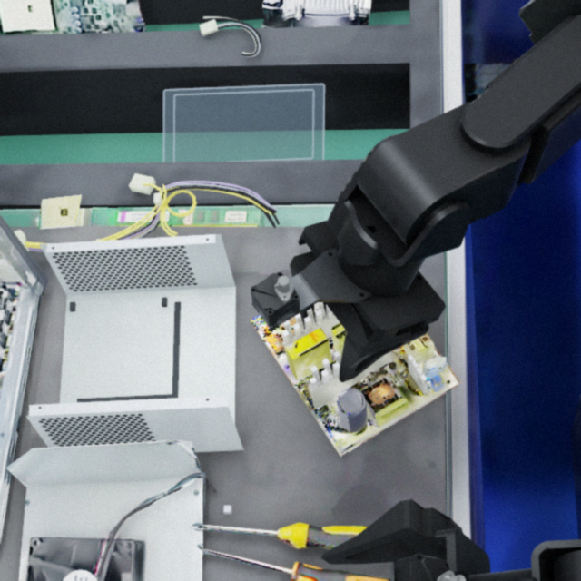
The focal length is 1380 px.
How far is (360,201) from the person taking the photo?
0.959 m

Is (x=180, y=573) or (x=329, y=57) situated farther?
(x=329, y=57)

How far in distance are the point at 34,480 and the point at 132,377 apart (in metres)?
0.113

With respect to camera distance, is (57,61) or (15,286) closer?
(15,286)

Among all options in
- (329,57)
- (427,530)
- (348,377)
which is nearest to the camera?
(427,530)

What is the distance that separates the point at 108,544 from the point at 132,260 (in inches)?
8.73

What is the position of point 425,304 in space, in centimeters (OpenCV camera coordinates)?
(9.6, 1.0, 98.5)

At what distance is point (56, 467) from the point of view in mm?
1019

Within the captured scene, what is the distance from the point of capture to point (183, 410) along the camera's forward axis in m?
0.988

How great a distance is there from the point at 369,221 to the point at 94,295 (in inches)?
11.38

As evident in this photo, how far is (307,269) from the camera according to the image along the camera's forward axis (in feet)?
3.168

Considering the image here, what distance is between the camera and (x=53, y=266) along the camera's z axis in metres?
1.090

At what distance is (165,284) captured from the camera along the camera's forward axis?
1.120 m

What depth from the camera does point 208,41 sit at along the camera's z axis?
1252mm

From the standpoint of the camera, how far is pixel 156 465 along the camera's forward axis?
102.3 centimetres

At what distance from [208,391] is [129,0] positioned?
17.01 inches

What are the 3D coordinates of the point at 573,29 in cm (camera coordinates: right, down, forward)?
(20.0, -18.5, 97.7)
